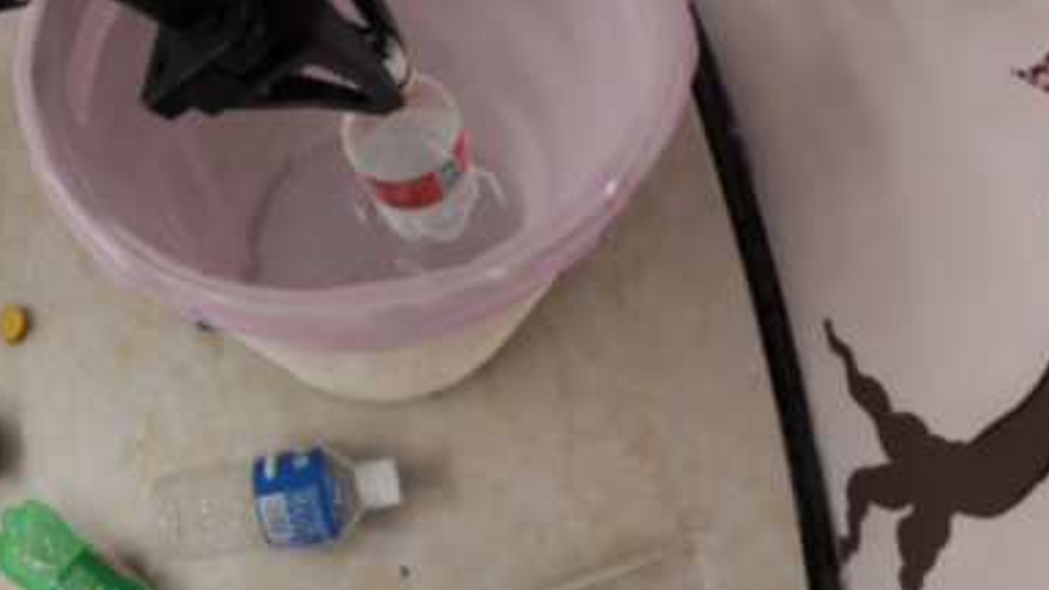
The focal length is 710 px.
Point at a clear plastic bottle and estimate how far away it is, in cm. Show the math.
Position in the image: (381, 151)
Edge pixels: (355, 174), (459, 114)
Size in the image = √((459 − 355)² + (174 − 114)²) = 120 px
Real size ≈ 5.9 cm
Distance from the camera = focal length × real size / size in the image = 710 × 5.9 / 120 = 34.9 cm
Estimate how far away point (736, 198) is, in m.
0.57
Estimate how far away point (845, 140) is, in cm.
46.2
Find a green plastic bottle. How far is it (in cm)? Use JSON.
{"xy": [72, 588], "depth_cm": 35.9}
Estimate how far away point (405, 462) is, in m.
0.47
